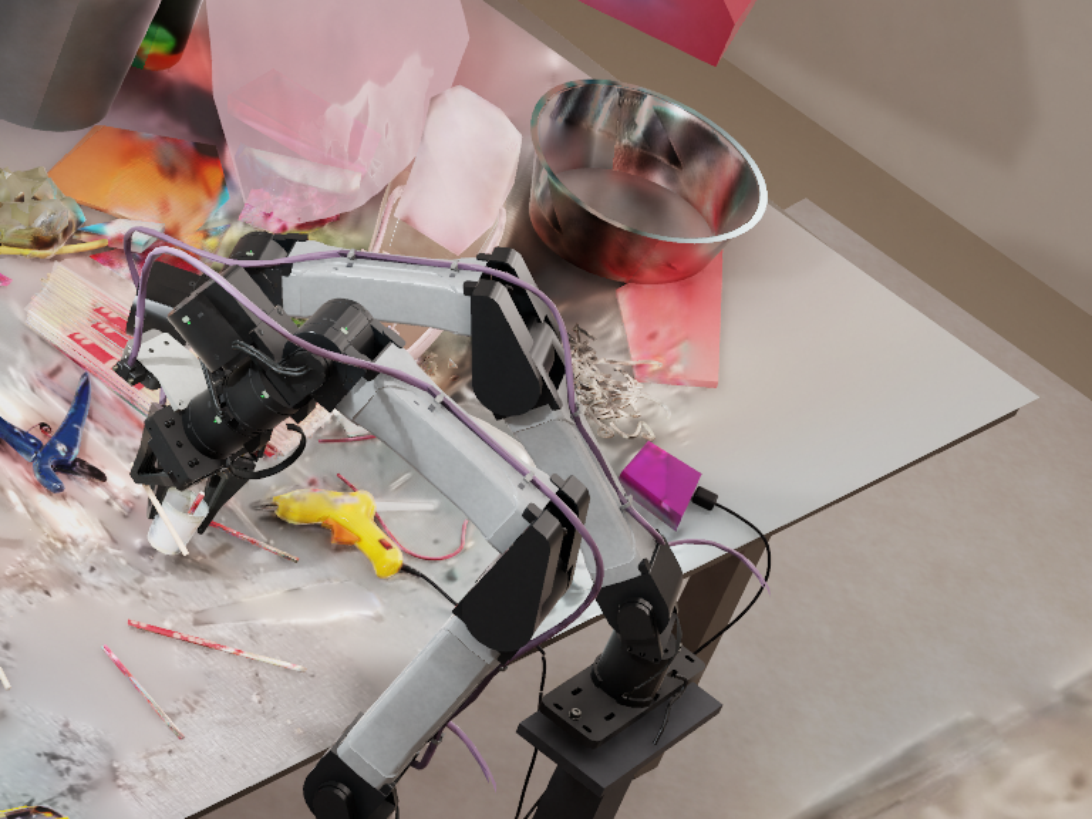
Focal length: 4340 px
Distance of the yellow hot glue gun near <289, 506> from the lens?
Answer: 416 cm
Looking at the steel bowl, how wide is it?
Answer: 27 cm
